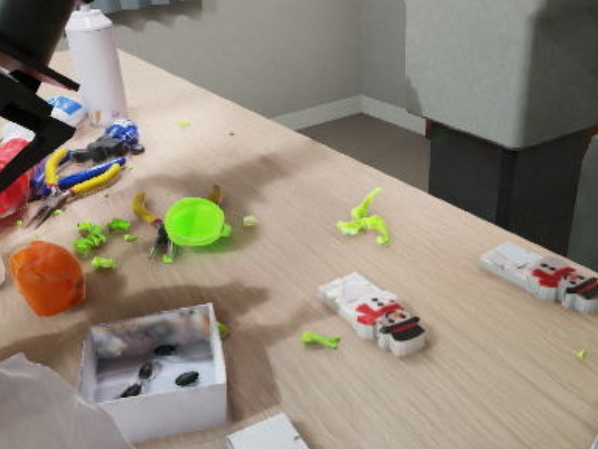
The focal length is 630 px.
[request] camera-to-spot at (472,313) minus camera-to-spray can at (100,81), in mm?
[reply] -343 millimeters
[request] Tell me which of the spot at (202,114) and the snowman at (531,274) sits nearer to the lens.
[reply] The snowman at (531,274)
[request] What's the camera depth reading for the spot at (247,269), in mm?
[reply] 452 millimeters
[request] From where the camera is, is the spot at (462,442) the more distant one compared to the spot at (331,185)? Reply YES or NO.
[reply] NO
